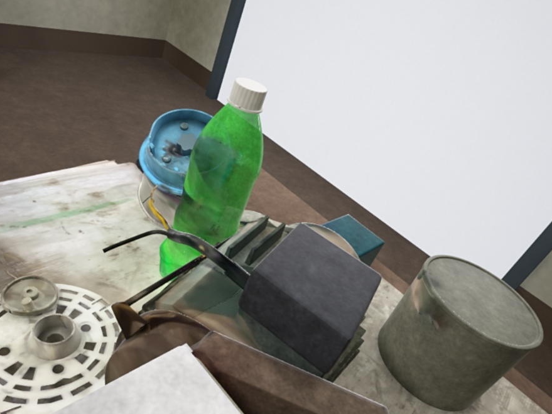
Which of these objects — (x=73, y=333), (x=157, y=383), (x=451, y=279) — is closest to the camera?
(x=157, y=383)

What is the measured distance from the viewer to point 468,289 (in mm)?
449

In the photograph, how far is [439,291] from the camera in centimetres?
42.7

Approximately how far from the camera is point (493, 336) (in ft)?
1.305

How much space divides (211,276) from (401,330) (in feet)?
0.822

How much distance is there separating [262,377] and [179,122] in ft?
1.125

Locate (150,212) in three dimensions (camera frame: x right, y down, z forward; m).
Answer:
(-0.156, 0.006, 0.525)

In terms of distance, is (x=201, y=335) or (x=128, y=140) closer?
(x=201, y=335)

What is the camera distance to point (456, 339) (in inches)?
15.96

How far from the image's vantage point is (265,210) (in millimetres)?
649

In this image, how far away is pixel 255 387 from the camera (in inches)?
8.73

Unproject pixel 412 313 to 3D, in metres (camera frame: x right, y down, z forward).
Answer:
(0.139, 0.109, 0.444)

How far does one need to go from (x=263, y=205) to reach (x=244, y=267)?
345 millimetres

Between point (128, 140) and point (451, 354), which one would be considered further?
point (128, 140)

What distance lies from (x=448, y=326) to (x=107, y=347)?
306 millimetres

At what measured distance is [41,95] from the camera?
1.850 m

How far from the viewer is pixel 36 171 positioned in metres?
1.413
